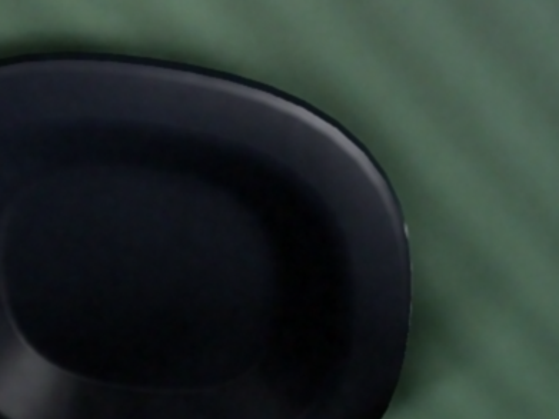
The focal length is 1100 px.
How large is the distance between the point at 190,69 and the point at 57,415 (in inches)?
2.03

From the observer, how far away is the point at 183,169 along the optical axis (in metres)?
0.12

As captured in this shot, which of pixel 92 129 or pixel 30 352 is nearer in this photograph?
pixel 92 129

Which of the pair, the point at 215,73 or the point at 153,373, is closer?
the point at 215,73

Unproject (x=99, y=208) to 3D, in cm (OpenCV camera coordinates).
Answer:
(-2.0, 0.0, 12.4)

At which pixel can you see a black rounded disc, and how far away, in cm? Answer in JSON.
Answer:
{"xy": [49, 200], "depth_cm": 12.3}

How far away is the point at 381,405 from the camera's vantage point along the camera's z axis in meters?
0.14

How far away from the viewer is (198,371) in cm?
13.8

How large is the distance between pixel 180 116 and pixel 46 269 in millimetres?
29

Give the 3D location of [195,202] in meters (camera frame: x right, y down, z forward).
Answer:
(-0.009, -0.001, 0.124)

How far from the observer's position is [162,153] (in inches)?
4.64

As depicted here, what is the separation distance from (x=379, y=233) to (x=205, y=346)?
2.8 cm

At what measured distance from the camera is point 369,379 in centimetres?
13.3

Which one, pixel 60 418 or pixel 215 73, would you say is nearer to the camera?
pixel 215 73

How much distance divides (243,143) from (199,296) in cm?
2.5

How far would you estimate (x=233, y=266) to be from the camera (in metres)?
0.13

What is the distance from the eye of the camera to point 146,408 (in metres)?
0.14

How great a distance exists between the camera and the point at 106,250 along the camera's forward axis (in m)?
0.13
